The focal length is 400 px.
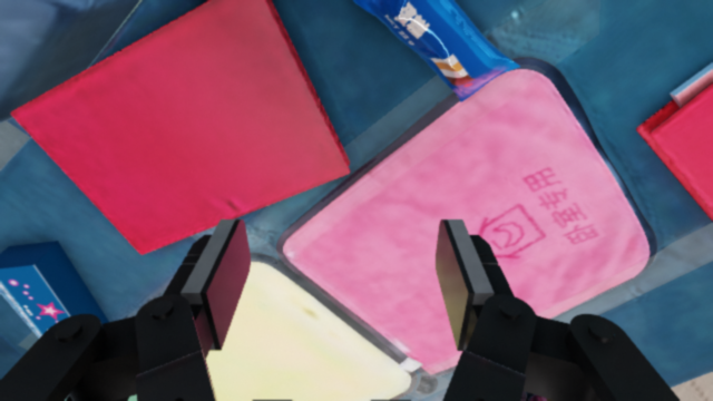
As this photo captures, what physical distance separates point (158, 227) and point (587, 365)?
14.17 inches

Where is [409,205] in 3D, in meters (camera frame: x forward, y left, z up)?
(0.369, -0.049, -0.005)

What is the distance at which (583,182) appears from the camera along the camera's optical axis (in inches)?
13.83

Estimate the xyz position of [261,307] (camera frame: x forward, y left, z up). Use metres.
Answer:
(0.438, 0.104, -0.118)

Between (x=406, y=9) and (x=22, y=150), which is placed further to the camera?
(x=22, y=150)

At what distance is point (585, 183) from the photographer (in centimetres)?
35.2

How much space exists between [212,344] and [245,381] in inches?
17.69

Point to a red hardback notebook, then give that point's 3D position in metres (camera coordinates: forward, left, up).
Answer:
(158, 149), at (0.321, 0.159, 0.041)

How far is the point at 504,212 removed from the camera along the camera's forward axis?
374 mm

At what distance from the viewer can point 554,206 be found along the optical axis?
0.369 m

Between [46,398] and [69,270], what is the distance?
39.9 cm

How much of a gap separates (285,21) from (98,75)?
0.142 meters

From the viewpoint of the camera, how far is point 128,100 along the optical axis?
0.985 feet

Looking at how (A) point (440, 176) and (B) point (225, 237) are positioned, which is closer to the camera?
(B) point (225, 237)

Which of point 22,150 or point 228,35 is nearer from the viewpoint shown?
point 228,35

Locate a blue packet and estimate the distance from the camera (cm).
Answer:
(471, 67), 26.2 cm

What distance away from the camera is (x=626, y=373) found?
3.17 inches

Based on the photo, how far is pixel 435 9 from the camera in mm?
244

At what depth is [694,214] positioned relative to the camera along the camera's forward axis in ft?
1.255
